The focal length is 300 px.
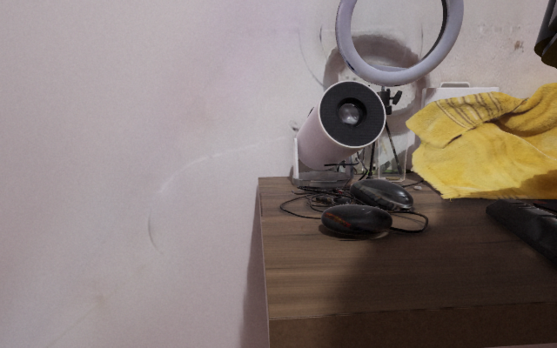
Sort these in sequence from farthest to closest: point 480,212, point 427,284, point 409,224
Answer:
1. point 480,212
2. point 409,224
3. point 427,284

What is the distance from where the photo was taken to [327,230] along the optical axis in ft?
1.07

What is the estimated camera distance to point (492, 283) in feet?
0.71

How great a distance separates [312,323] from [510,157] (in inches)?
19.21

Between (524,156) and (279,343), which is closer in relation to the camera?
(279,343)

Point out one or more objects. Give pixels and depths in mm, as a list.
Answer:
- black wired mouse [378, 190]: 392 mm
- black remote [513, 213]: 320 mm
- ring light [370, 73]: 560 mm
- white projector [351, 105]: 431 mm
- clear container [394, 146]: 551 mm

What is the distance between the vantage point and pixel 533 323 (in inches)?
7.72

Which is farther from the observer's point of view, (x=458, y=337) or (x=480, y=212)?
(x=480, y=212)

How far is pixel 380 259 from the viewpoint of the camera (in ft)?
0.84

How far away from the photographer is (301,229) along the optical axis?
33.2 cm

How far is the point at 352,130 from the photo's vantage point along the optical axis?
0.42 m

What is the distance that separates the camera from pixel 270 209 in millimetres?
409

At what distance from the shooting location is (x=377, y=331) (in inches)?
7.47

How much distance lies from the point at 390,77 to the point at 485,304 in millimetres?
457

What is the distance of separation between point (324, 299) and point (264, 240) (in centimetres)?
11.2

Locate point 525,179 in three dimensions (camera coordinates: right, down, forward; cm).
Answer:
(36.9, 0.8, 45.6)

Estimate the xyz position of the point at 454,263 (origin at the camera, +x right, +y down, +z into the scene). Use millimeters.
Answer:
(143, 73, 248)

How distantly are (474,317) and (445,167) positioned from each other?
39.2cm
